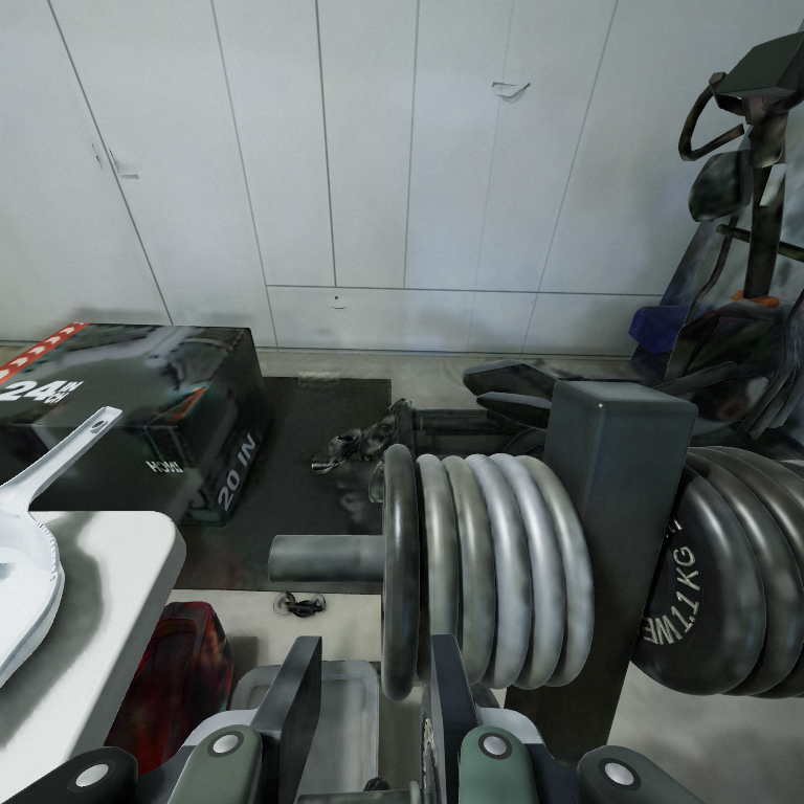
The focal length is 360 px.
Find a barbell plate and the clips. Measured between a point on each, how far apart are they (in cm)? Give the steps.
Barbell plate: at (403, 655), depth ≈ 15.1 cm
Clips: at (310, 607), depth ≈ 112.7 cm
Difference across the image ≈ 60.4 cm
Depth difference = 112.7 − 15.1 = 97.6 cm
Total distance = √(difference across the image² + depth difference²) = √(60.4² + 97.6²) = 114.8 cm
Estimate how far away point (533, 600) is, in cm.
16.2
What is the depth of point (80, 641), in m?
0.312
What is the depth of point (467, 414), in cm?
194.7
